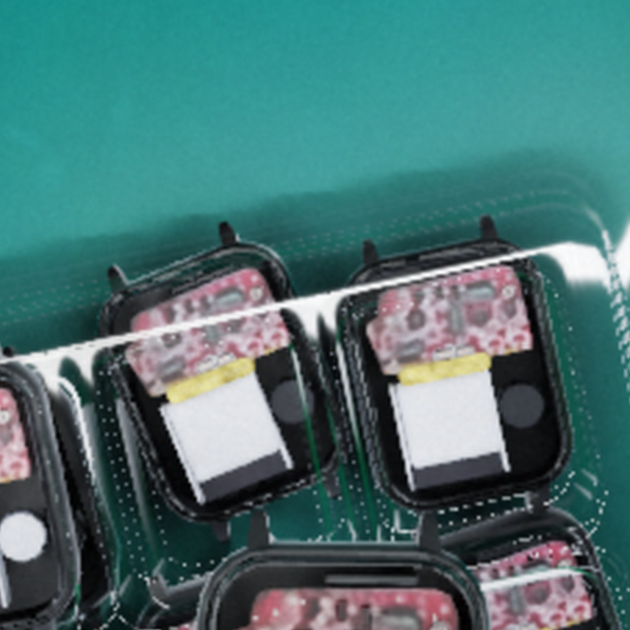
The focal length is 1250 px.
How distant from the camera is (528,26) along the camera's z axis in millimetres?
238

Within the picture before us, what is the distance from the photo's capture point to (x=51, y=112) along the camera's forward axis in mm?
239

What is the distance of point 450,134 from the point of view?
24.0 cm

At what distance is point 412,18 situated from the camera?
237 millimetres

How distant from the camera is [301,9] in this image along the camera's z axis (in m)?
0.237

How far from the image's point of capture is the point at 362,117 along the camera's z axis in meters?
0.239

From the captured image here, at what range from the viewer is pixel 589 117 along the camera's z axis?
240 mm

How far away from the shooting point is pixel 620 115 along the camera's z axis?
240 mm

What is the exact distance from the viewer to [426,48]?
0.781ft
